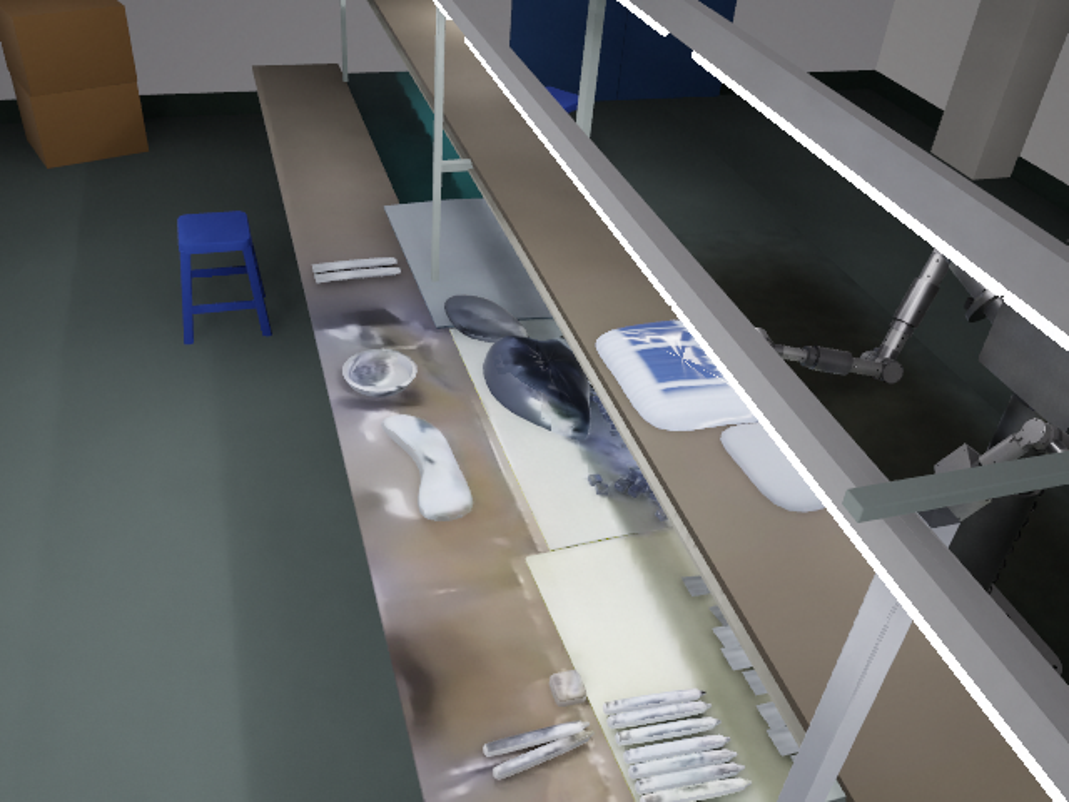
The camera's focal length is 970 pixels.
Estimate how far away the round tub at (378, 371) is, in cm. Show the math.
Real size ≈ 19.8 cm
Edge pixels: (342, 373), (415, 373)
Apparent size = 415 - 342 = 73 px
Distance from the camera = focal length × real size / apparent size = 970 × 19.8 / 73 = 263.1 cm
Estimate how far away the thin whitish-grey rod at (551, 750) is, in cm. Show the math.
Real size ≈ 20.9 cm
Edge pixels: (492, 775), (594, 732)
Apparent size = √((594 - 492)² + (775 - 732)²) = 111 px
Distance from the camera = focal length × real size / apparent size = 970 × 20.9 / 111 = 182.6 cm
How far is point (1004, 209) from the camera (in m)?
1.559
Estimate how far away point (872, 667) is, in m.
1.069
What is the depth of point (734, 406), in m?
1.935
